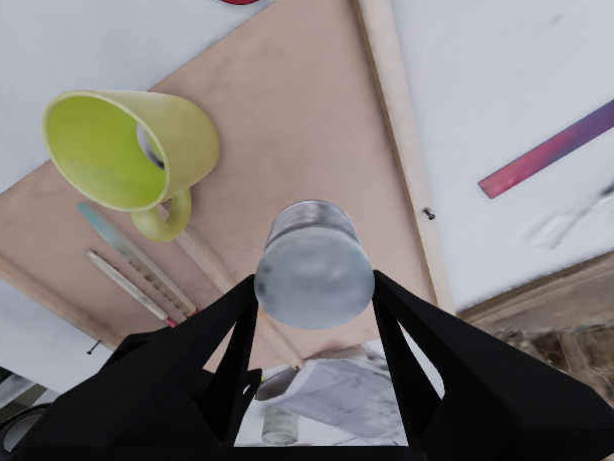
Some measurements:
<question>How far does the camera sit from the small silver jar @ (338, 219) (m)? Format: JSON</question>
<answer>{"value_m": 0.120}</answer>
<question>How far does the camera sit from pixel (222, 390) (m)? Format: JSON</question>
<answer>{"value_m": 0.085}</answer>
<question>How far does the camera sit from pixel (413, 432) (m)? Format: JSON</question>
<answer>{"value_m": 0.074}</answer>
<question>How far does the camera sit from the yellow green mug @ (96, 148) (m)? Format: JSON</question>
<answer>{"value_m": 0.174}</answer>
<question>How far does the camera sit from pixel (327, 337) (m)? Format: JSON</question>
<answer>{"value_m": 0.385}</answer>
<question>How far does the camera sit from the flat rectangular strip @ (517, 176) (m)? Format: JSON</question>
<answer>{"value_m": 0.240}</answer>
